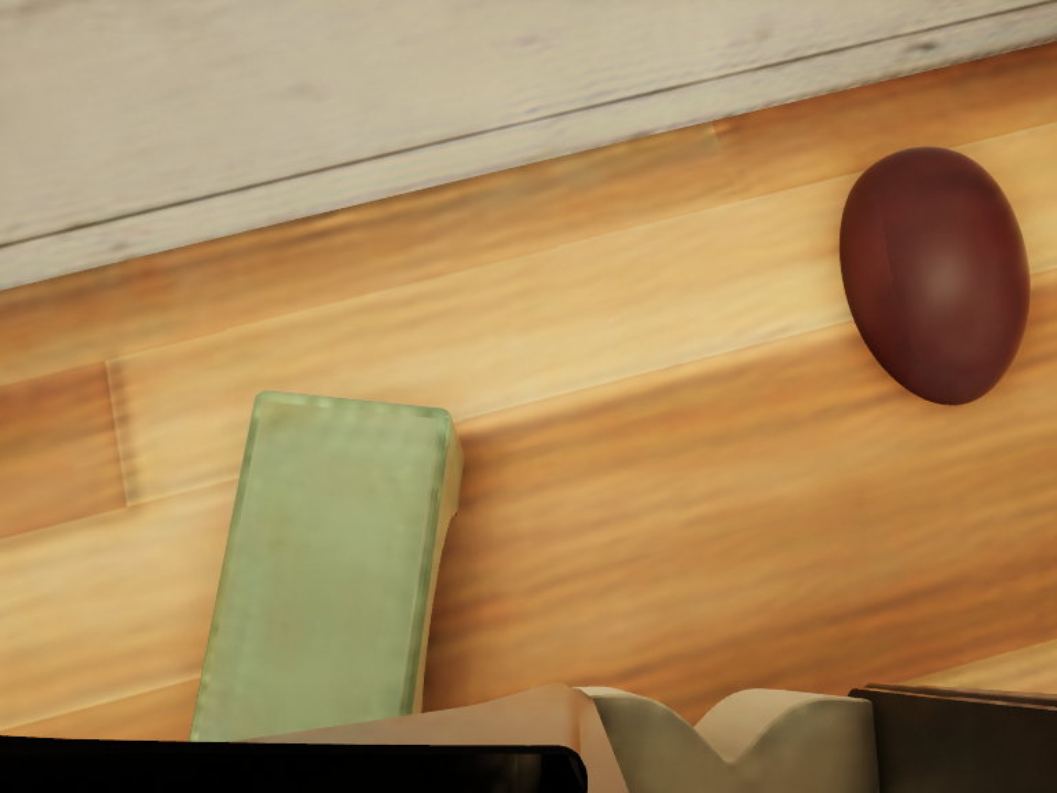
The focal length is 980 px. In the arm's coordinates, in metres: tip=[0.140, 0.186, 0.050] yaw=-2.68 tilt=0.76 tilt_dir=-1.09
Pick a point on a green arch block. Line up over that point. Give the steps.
Green arch block: at (375, 530)
Spot straight below the gripper: (622, 705)
Error right in the image ≈ -0.037 m
Error up in the image ≈ 0.024 m
Image right, in the arm's axes = (cos(yaw), sin(yaw)) = (cos(-2.68), sin(-2.68)) = (-0.895, -0.445)
Image up, in the arm's axes = (-sin(yaw), cos(yaw)) = (0.445, -0.895)
Move = error right × image right + error up × image up = -0.037 × (-0.895, -0.445) + 0.024 × (0.445, -0.895) = (0.044, -0.005) m
Goal = tip + move = (0.140, 0.186) + (0.044, -0.005) = (0.184, 0.181) m
Distance to move = √(0.044² + (-0.005)²) = 0.044 m
Already lined up (within 0.02 m)? 0.044 ≥ 0.02, so no
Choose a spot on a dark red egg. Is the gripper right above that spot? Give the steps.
Dark red egg: at (944, 347)
Spot straight below the gripper: (622, 705)
Error right in the image ≈ 0.055 m
Error up in the image ≈ 0.059 m
Image right, in the arm's axes = (cos(yaw), sin(yaw)) = (cos(-2.68), sin(-2.68)) = (-0.895, -0.445)
Image up, in the arm's axes = (-sin(yaw), cos(yaw)) = (0.445, -0.895)
Move = error right × image right + error up × image up = 0.055 × (-0.895, -0.445) + 0.059 × (0.445, -0.895) = (-0.023, -0.077) m
Goal = tip + move = (0.140, 0.186) + (-0.023, -0.077) = (0.117, 0.109) m
Distance to move = √((-0.023)² + (-0.077)²) = 0.080 m
Lined up (within 0.02 m)? 0.080 ≥ 0.02, so no
